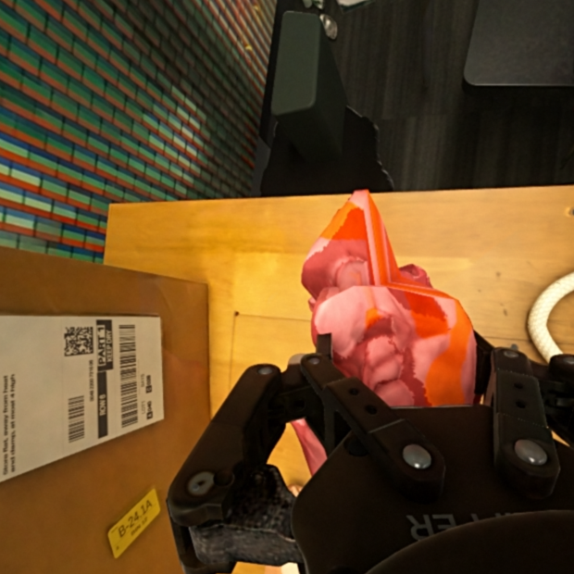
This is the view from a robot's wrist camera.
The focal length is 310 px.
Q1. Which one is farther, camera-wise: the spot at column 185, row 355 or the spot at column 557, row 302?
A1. spot at column 185, row 355

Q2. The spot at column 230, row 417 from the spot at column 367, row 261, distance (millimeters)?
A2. 100

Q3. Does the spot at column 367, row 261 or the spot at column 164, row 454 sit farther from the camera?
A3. spot at column 164, row 454

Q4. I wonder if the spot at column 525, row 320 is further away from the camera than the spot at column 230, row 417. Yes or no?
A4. yes

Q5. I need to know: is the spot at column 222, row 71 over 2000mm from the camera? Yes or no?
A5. no

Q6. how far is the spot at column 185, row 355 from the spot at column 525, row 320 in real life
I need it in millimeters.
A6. 349

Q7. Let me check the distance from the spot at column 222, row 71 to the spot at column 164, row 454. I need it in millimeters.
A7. 1107

